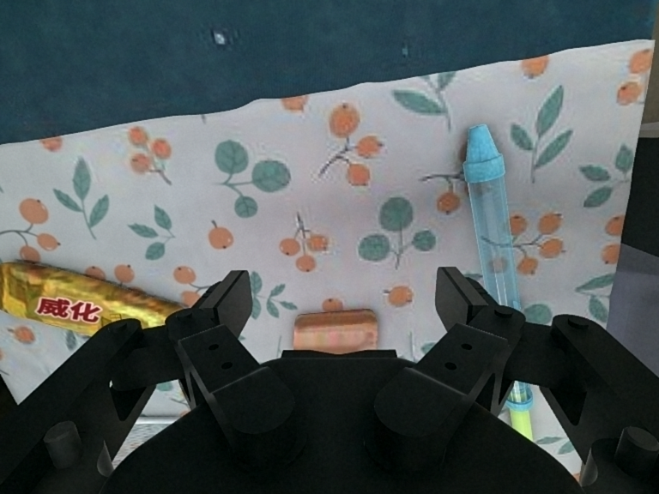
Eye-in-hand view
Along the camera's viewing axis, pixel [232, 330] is 0.13 meters out.
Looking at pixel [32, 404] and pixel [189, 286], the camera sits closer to pixel [32, 404].
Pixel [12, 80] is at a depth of 0.29 meters.
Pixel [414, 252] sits 0.33 meters from the camera.
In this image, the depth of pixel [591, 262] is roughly 0.32 meters.
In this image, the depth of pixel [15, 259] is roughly 0.35 meters.
